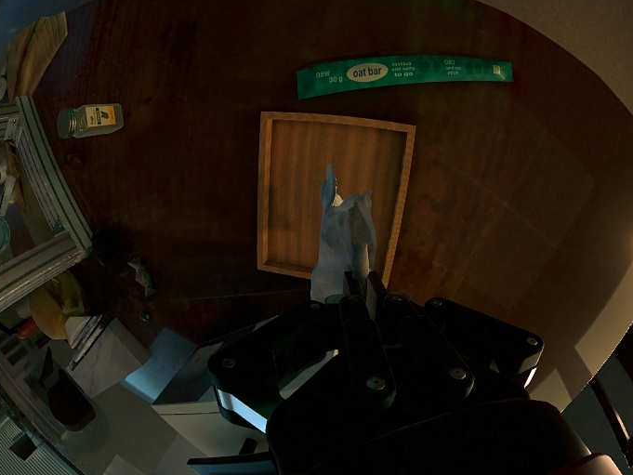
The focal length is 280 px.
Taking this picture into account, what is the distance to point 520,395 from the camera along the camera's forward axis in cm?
6.2

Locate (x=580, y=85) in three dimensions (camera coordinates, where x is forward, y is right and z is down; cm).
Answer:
(21.4, 34.1, -19.6)

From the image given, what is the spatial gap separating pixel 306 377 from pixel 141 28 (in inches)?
20.80

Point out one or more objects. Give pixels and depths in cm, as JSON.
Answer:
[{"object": "crumpled cloth", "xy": [348, 219], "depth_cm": 16.4}, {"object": "bottle lid", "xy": [67, 126], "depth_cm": 25.9}, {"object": "green flat strip", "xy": [374, 72], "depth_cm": 26.8}]

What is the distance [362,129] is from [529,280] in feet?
1.011

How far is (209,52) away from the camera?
299 mm

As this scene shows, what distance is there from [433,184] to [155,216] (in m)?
0.409

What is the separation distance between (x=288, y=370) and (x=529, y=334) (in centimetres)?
10.0

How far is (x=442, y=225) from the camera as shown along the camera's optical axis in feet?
1.064

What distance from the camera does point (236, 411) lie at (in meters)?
0.079

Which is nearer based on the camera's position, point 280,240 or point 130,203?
point 280,240

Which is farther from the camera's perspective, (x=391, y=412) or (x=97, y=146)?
(x=97, y=146)

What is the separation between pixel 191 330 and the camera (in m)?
0.483

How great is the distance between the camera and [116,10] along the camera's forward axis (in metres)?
0.284

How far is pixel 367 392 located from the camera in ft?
0.215

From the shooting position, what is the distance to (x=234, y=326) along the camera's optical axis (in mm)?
453

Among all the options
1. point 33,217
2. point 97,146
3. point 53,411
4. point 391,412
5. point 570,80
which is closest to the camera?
point 391,412

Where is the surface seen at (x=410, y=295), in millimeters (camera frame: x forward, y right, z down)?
(366, 128, 78)
